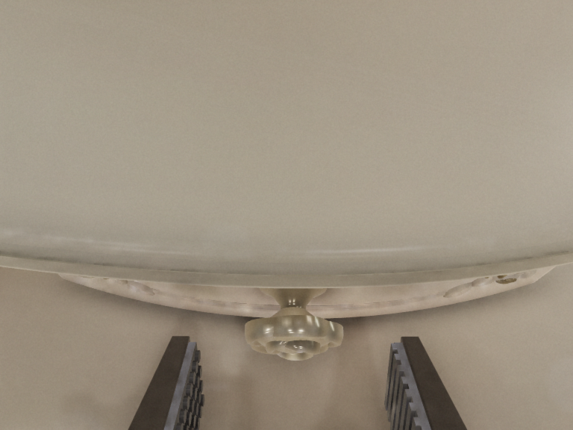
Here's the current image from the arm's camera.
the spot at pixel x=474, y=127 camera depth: 11 centimetres.
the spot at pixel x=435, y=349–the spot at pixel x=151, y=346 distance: 10 centimetres.
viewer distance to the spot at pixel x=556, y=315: 18 centimetres.
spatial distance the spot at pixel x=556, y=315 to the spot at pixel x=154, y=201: 15 centimetres.
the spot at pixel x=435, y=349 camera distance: 17 centimetres.
